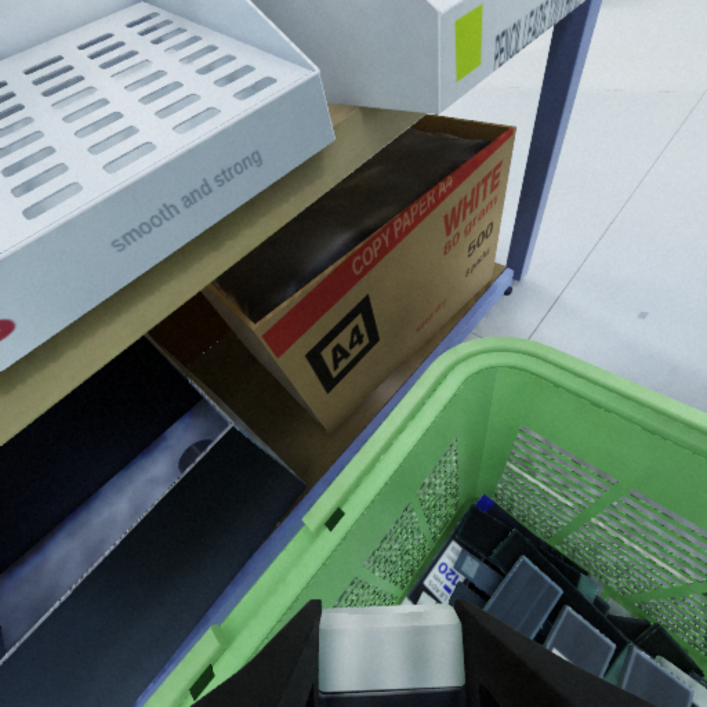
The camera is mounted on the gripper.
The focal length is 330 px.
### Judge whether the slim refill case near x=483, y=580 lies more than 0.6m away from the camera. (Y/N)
N

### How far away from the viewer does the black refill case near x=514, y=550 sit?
0.264m

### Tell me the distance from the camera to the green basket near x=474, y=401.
0.218m

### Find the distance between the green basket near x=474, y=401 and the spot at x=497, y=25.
0.187m

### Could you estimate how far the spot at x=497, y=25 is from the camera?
0.132m

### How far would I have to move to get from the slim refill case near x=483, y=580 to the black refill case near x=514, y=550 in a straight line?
0.035m

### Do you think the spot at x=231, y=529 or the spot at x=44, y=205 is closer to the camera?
the spot at x=44, y=205

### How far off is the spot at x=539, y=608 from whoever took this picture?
0.235m

